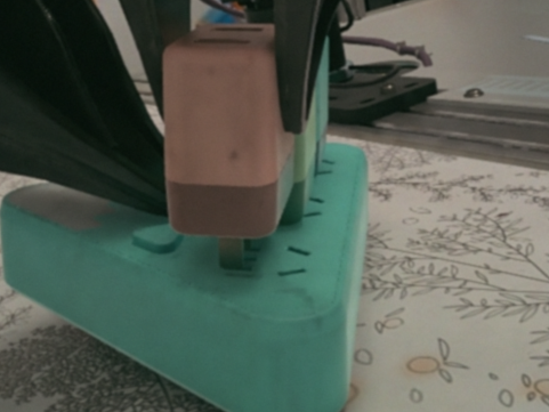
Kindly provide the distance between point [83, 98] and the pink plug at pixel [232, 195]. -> 6.8 cm
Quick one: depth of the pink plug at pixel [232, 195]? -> 19.5 cm
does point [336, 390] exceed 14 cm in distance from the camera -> yep
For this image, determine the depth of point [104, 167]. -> 23.5 cm
